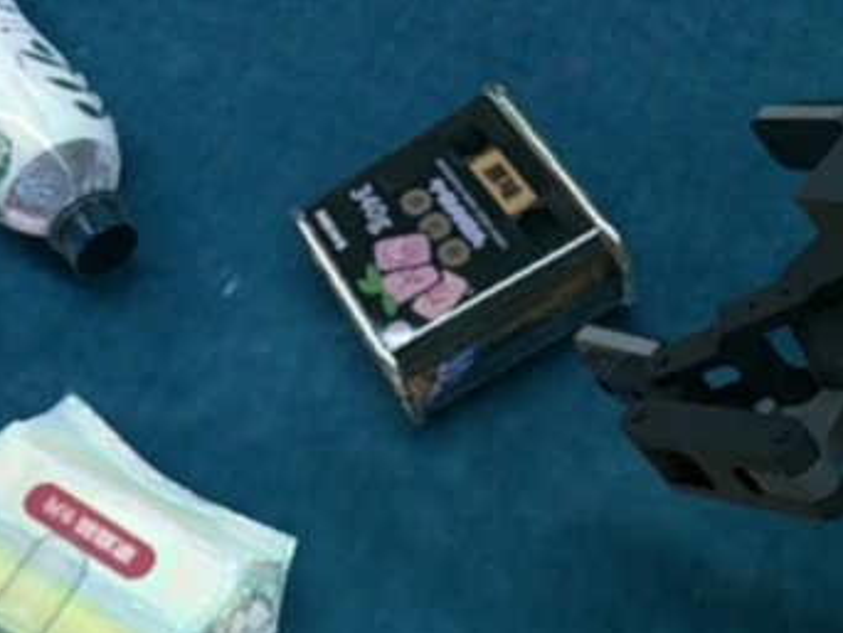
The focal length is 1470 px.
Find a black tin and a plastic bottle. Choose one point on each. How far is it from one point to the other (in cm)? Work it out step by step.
Black tin: at (489, 252), depth ≈ 52.9 cm
Plastic bottle: at (1, 67), depth ≈ 61.3 cm
Gap in the image plane ≈ 20.2 cm
Depth gap = 61.3 − 52.9 = 8.4 cm
Straight-line distance = √(gap in the image plane² + depth gap²) = √(20.2² + 8.4²) = 21.9 cm
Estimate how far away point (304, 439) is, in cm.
56.3
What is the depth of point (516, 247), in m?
0.527
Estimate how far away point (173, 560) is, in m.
0.480
